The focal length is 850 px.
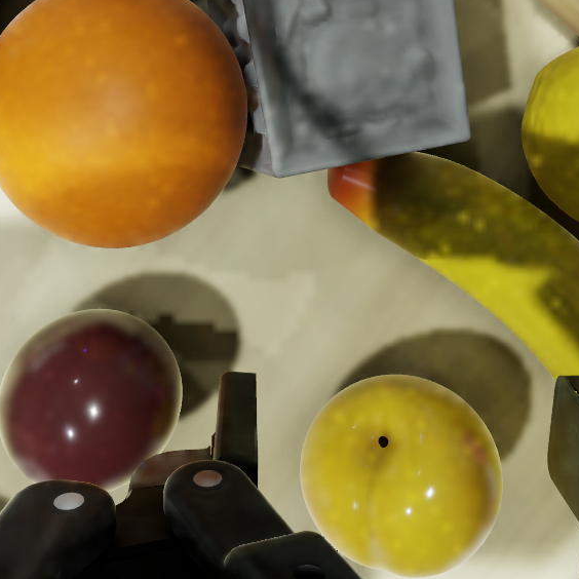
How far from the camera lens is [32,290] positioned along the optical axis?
0.873ft

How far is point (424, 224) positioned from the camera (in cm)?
25.6

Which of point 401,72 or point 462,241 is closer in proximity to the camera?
point 401,72

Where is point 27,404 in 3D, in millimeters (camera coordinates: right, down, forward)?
(-71, 31, 229)

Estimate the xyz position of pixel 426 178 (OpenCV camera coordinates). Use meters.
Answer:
(0.041, -0.033, 0.255)

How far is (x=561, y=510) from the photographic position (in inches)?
12.57

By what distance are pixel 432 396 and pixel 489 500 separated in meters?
0.033

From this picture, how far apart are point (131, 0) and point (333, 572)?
154 mm

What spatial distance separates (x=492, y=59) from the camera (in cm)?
28.0

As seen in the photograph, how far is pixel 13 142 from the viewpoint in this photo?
20.0cm

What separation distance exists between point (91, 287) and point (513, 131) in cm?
14.9

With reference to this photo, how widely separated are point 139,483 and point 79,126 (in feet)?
0.315

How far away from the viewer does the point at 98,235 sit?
216 mm

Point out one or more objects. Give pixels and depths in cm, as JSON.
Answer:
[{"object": "yellow apple", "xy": [386, 499], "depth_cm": 24.1}, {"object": "dark red plum", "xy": [63, 419], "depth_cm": 22.5}, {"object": "orange fruit", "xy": [112, 140], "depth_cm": 19.5}, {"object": "grey block", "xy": [368, 11], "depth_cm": 21.7}]

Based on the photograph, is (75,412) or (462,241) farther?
(462,241)

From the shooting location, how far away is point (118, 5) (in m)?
0.200

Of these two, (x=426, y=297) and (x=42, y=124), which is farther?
(x=426, y=297)

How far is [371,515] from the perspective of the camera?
245mm
